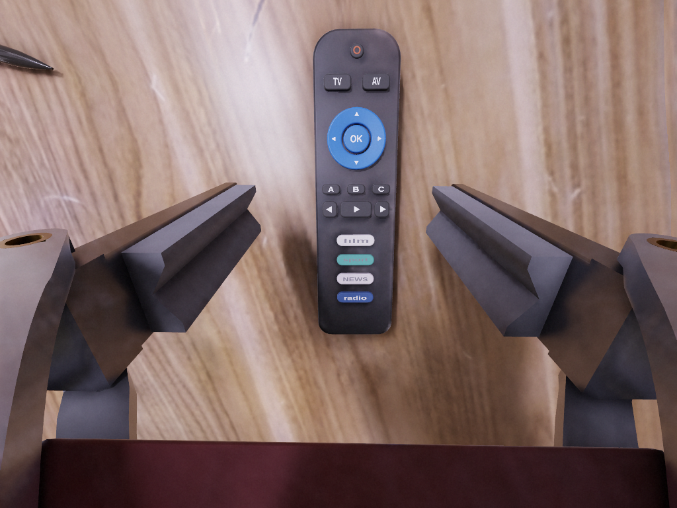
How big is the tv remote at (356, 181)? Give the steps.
True size ≈ 14.0 cm
Endpoints: (356, 28), (356, 334)
Apparent size = 334 − 28 = 306 px
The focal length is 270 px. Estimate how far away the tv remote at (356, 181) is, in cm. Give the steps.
Distance = focal length × true size / apparent size = 270 × 14.0 / 306 = 12.4 cm
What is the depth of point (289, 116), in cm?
13.9
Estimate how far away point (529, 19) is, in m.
0.13
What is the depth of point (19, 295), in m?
0.03
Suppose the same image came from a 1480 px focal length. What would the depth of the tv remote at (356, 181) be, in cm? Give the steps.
Distance = focal length × true size / apparent size = 1480 × 14.0 / 306 = 67.7 cm
